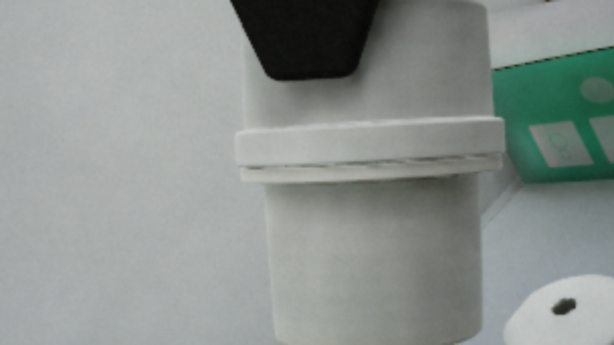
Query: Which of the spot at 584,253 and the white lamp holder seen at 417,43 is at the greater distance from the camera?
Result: spot at 584,253
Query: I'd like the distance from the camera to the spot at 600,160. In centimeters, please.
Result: 46.5
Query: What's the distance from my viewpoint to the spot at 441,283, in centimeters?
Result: 14.8
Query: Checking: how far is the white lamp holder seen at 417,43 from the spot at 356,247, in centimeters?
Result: 3.5
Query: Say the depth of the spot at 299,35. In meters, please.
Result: 0.138
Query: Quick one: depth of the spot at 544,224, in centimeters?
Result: 46.2
